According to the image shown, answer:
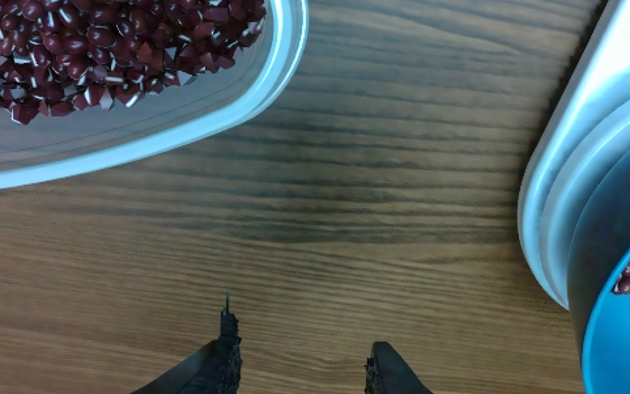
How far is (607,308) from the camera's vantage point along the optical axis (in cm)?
24.7

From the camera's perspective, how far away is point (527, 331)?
1.032 ft

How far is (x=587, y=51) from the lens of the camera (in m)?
0.221

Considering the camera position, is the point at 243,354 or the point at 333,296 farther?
the point at 243,354

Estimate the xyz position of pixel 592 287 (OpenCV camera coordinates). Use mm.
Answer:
(95, 31, 178)

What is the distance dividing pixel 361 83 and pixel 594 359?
159 millimetres

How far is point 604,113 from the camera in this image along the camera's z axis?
0.734ft

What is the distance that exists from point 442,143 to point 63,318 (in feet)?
0.796

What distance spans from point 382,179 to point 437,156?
0.030m

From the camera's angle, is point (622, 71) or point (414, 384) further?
point (622, 71)

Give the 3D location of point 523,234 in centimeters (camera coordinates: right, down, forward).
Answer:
(10.2, 1.9, 25.7)

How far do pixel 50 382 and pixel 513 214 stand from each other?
305mm

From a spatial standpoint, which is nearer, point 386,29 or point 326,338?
point 386,29

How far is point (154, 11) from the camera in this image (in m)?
0.205

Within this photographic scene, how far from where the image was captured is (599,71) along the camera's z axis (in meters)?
0.216

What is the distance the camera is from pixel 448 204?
276mm

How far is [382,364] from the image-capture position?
4.52 inches
